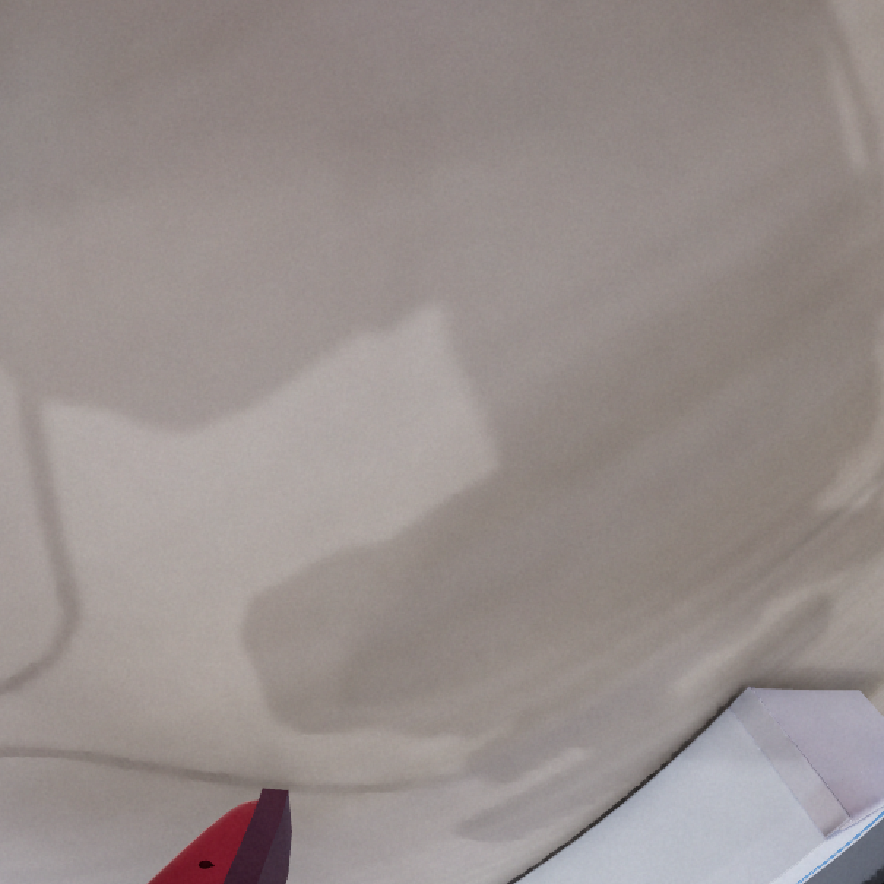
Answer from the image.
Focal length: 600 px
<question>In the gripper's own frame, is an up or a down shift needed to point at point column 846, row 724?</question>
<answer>down</answer>
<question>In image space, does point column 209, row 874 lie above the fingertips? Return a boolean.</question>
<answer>false</answer>
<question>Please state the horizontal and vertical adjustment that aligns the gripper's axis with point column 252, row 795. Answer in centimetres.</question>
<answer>left 2.3 centimetres, then down 2.0 centimetres</answer>
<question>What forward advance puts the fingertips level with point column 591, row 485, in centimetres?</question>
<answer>1.1 centimetres</answer>
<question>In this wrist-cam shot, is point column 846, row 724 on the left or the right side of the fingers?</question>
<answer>right</answer>
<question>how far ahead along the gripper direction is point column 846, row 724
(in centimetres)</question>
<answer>4.1 centimetres</answer>
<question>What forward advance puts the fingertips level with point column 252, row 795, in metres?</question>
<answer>0.021 metres</answer>
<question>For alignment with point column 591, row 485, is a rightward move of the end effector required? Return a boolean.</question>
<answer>true</answer>
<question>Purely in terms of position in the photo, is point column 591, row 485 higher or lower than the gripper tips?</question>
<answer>higher</answer>
